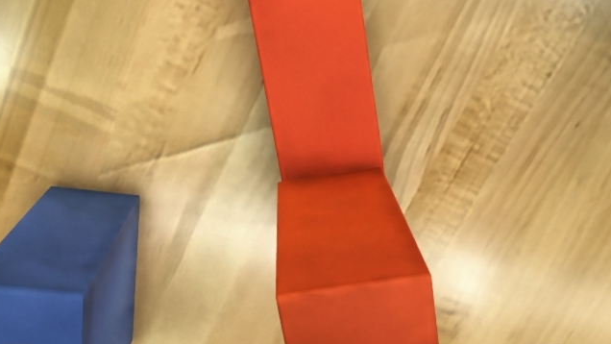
Q: Q: distance between the spot at [417, 44] and the upright red block seen at [361, 253] in millimeters? Format: JSON
A: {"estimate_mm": 111}
Q: Q: distance between the spot at [187, 87] and the spot at [402, 76] in millimeters? Format: JSON
A: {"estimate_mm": 86}
Q: Q: distance between the spot at [253, 299] and the spot at [93, 188] in millimeters? Format: JSON
A: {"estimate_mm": 86}
